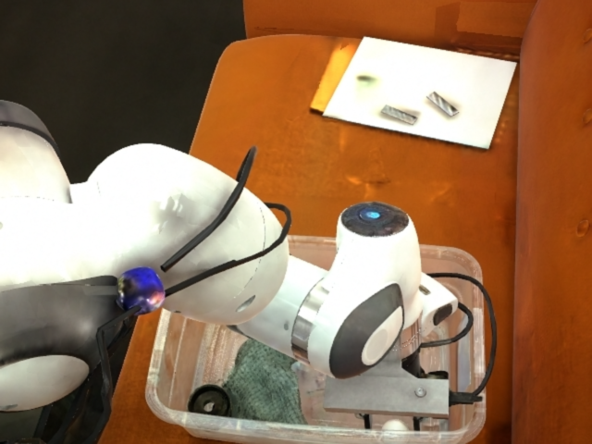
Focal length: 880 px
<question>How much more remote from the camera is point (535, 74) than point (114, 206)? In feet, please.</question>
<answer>2.8 ft.</answer>
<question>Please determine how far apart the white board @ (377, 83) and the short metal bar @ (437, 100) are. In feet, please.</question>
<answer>0.4 ft.</answer>
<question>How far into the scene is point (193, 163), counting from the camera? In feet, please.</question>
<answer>2.0 ft.</answer>
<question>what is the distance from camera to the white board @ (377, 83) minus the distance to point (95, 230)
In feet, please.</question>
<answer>3.2 ft.</answer>
